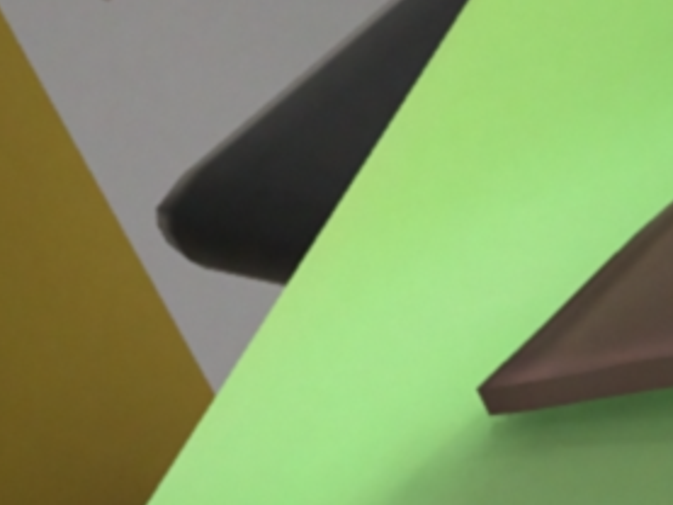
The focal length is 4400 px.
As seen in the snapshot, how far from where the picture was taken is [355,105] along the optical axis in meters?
1.728

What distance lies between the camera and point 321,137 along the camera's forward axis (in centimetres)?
171.8

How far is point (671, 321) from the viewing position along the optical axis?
713mm

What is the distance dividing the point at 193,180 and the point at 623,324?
3.375 feet

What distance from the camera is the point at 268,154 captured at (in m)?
1.726

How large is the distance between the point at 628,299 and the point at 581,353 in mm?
12

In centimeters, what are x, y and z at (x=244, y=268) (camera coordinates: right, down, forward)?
(-3.6, 0.6, 170.8)

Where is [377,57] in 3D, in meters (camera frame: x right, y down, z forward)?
(0.016, -0.078, 1.756)

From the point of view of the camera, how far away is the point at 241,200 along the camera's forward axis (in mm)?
1709

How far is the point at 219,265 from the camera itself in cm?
172.3

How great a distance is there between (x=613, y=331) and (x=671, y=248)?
18mm

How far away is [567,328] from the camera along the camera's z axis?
72.9 centimetres

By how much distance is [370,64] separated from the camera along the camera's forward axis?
69.02 inches

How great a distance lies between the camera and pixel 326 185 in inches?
66.16

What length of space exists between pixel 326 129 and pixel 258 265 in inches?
2.51

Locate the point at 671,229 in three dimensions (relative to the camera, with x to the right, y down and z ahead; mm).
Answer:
(56, -4, 731)
